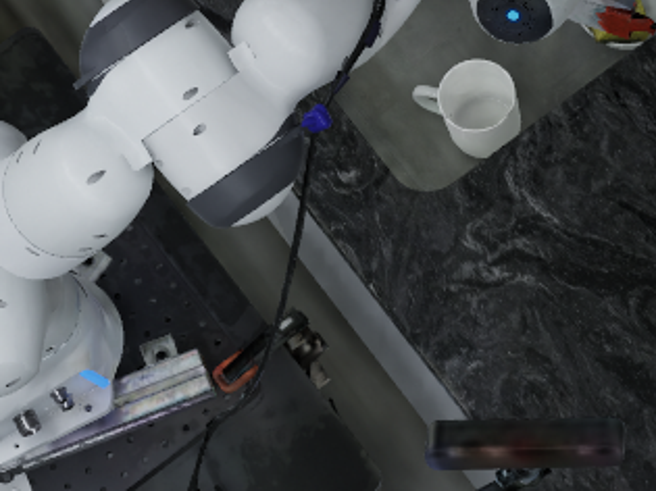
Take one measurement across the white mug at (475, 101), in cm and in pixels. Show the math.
Physical size: about 8.4 cm
Endpoints: (447, 128), (506, 73)
Size in the image = sqrt((506 - 447)^2 + (128 - 73)^2) = 81 px
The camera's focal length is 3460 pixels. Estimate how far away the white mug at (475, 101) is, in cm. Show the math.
Distance from the camera = focal length * physical size / size in the image = 3460 * 8.4 / 81 = 358.8 cm
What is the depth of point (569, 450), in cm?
302.0
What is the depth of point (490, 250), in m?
3.39
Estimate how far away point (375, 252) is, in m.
3.39
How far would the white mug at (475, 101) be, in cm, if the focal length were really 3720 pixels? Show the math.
Distance from the camera = focal length * physical size / size in the image = 3720 * 8.4 / 81 = 385.8 cm
